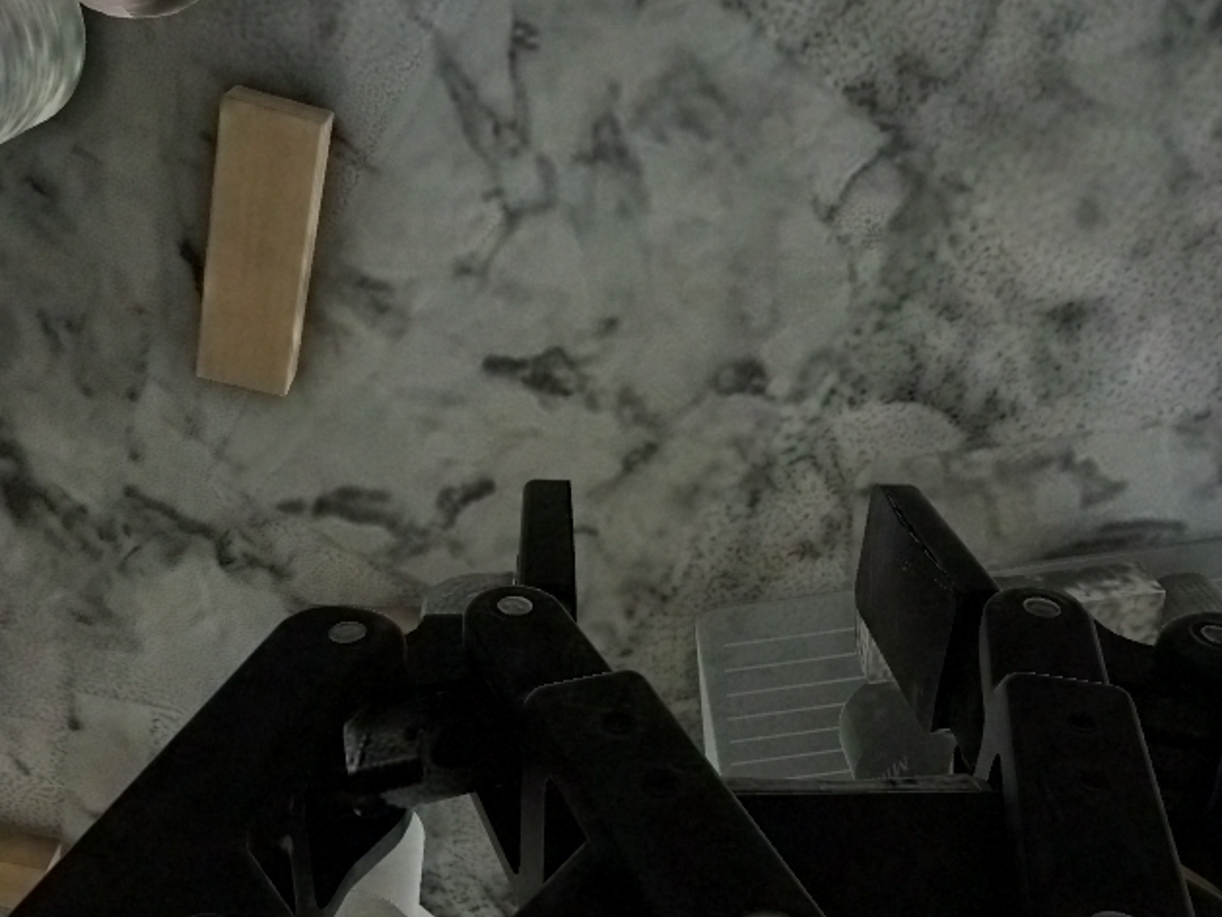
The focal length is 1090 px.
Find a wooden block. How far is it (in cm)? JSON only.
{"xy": [245, 282], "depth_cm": 28.6}
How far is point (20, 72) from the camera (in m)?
0.23
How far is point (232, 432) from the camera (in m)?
0.33
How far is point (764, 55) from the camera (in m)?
0.28
